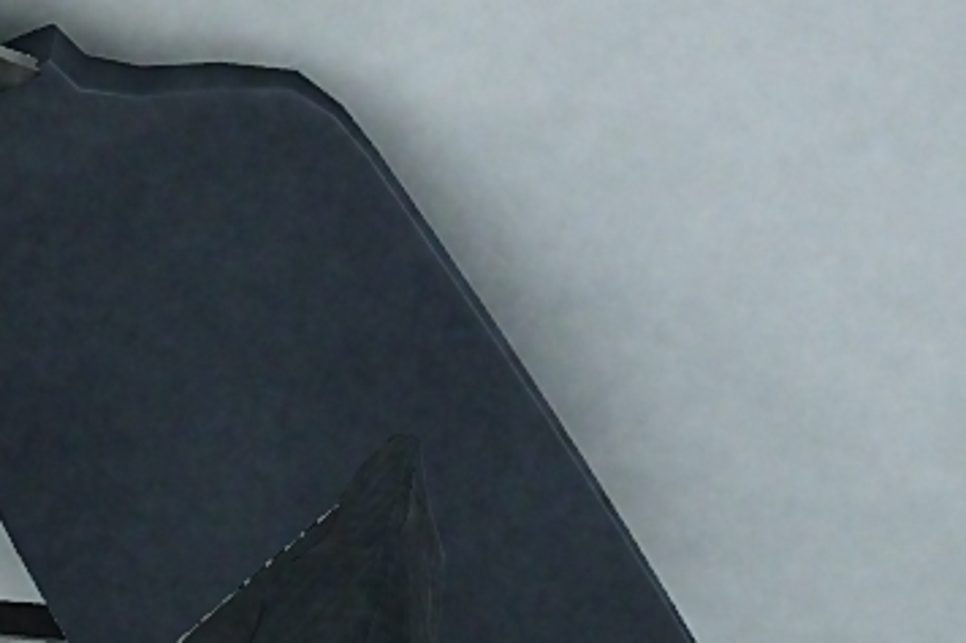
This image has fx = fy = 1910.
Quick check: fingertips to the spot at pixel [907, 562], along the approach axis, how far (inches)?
3.4 inches
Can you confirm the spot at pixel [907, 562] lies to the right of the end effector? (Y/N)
Y
